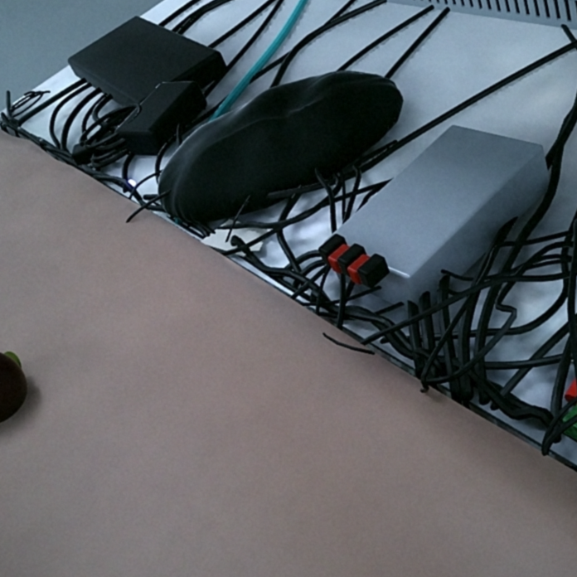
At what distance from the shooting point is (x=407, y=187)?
70.0cm

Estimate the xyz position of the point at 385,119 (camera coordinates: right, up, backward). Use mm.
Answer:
(91, 158, -827)

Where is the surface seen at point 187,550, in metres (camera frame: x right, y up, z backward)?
(-0.064, -0.166, -0.556)

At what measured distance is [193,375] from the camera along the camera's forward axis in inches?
26.61

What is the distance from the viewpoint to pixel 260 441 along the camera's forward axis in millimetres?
601

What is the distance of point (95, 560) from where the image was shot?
577mm

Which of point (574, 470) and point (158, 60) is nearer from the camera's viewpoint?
point (574, 470)

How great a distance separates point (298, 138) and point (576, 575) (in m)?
0.489

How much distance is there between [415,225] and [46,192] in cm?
49.7

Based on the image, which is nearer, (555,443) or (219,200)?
(555,443)

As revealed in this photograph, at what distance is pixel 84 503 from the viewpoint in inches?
24.34

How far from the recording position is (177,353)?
27.61 inches

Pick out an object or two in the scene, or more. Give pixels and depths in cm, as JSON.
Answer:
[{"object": "black pouch", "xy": [286, 143], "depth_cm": 81.9}, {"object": "silver grey box", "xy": [500, 184], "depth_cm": 66.2}]

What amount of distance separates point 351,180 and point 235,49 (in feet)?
1.277

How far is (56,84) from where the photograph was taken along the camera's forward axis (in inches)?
49.35

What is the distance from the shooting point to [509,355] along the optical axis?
1.947 feet

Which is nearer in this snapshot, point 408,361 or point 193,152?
point 408,361

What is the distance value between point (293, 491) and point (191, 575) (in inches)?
3.23
